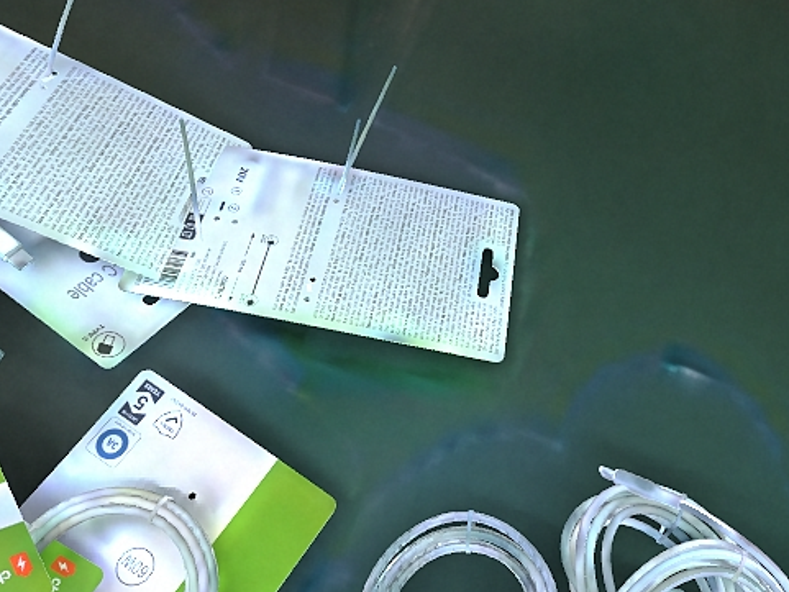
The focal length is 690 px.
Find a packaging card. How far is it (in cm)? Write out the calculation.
Pixel: (279, 228)
Edges: (178, 218), (511, 281)
Size in the image = √((511 - 178)² + (281 - 218)²) = 339 px
Actual size ≈ 16.6 cm
Distance from the camera = focal length × actual size / size in the image = 690 × 16.6 / 339 = 33.8 cm
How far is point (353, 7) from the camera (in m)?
0.464
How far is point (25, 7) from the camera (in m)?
0.432
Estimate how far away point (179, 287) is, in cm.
31.6
